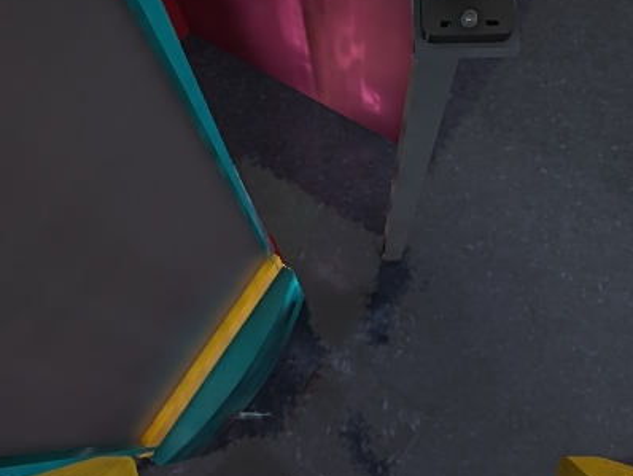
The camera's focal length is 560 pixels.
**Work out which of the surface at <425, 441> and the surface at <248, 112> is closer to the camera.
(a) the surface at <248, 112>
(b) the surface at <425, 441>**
(b)

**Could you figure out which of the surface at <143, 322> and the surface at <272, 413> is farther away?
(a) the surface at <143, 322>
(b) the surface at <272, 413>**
(b)

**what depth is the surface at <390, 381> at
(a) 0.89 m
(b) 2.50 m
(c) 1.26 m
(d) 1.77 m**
(c)

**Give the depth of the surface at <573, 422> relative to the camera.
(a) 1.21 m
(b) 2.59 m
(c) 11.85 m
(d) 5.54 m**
(a)

